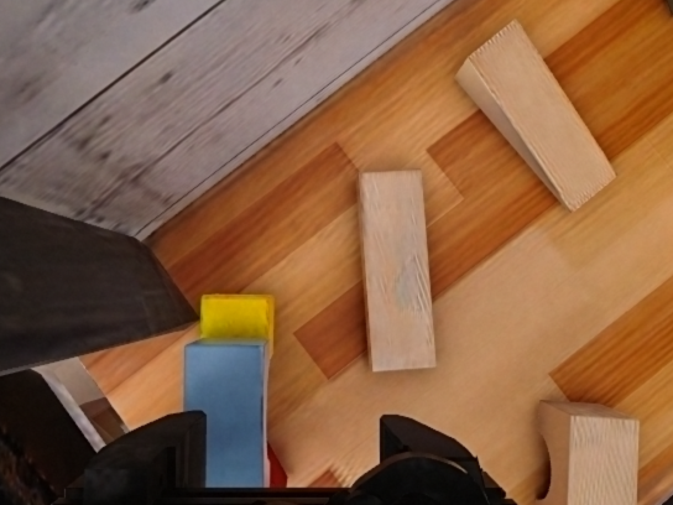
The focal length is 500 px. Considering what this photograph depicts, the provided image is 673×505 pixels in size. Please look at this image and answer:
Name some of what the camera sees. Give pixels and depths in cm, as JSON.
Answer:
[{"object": "plain wood block", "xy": [385, 229], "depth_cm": 22.8}]

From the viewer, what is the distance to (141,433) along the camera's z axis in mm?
123

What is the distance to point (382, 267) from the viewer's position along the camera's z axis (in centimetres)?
22.7

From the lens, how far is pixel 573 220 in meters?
0.249

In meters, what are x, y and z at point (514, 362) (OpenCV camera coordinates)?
(0.084, 0.052, 0.242)

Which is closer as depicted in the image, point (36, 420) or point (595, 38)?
point (595, 38)

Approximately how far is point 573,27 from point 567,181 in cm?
7.8

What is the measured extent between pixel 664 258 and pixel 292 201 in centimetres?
18.1

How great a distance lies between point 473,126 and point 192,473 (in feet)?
0.652

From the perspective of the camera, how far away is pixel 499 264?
0.805 ft

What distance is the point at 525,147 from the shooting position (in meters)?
0.241

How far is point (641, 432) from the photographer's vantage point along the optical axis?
0.797 feet

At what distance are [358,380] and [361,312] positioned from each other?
32 millimetres

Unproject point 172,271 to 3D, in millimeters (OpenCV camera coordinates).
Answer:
(-79, 9, 237)

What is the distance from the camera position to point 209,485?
174 millimetres

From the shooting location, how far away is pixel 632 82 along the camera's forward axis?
256mm

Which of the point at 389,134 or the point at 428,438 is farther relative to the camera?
the point at 389,134

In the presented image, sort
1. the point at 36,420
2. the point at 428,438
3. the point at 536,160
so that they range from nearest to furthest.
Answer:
the point at 428,438 < the point at 536,160 < the point at 36,420
